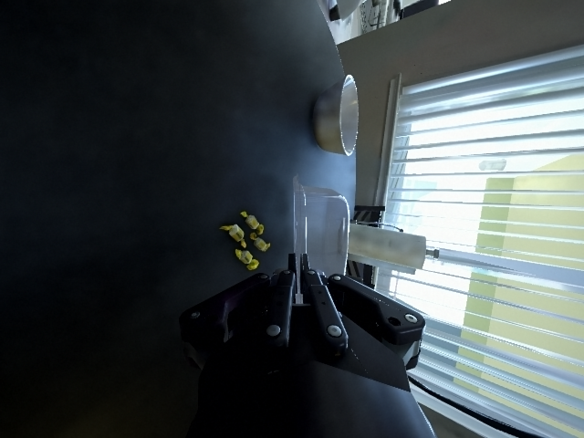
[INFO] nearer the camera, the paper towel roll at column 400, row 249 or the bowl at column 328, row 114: The bowl
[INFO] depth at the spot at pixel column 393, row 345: 0.085m
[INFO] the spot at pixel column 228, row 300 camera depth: 0.102m
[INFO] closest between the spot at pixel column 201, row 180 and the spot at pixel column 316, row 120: The spot at pixel column 201, row 180
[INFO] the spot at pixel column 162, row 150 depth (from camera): 0.168m
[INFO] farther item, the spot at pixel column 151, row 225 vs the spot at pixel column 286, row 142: The spot at pixel column 286, row 142
